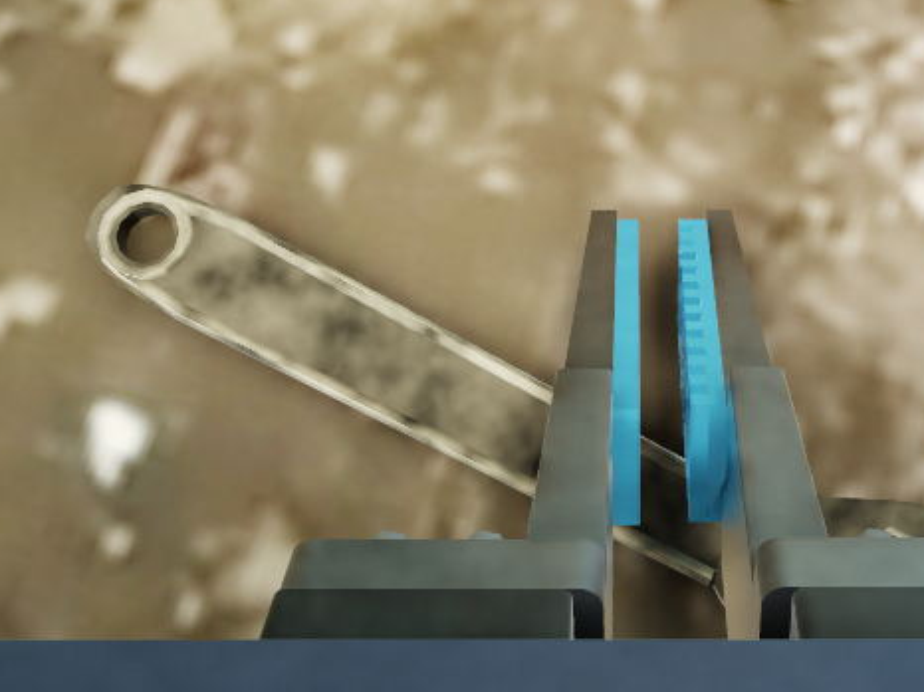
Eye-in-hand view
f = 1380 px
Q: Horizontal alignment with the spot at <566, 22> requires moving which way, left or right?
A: Left
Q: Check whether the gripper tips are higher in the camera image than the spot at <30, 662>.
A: Yes
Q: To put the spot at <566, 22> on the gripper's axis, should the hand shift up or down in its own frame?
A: Up
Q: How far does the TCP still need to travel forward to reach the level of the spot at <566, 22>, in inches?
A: 1.5 in
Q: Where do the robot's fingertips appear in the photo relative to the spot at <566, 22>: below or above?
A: Below
